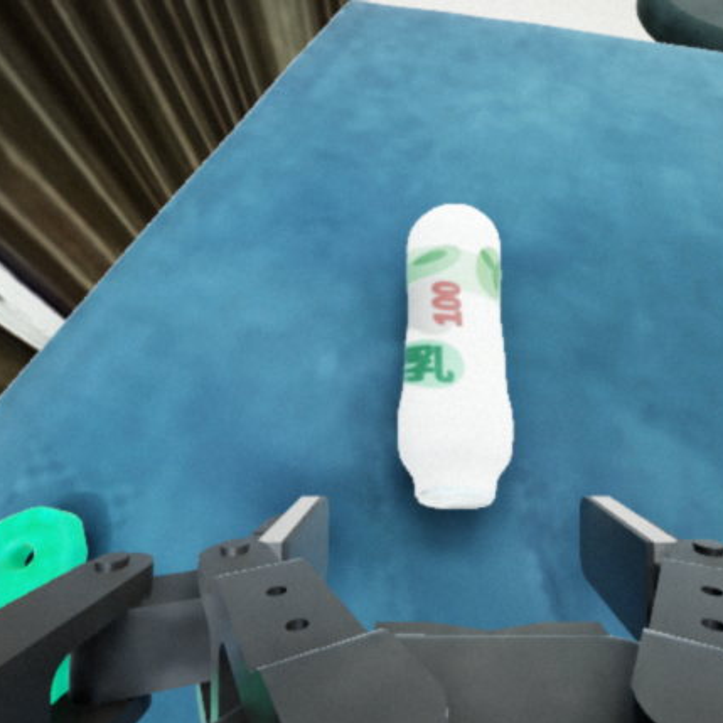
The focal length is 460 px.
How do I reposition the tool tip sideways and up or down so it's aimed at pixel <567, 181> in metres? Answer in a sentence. To center pixel <567, 181> on the tool axis, the gripper moves 0.064 m to the right and 0.141 m up.
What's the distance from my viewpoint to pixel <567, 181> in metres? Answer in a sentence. The distance from the camera to pixel <567, 181> is 0.229 m.
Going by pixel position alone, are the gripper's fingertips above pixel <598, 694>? Yes.
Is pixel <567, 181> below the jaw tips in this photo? No.
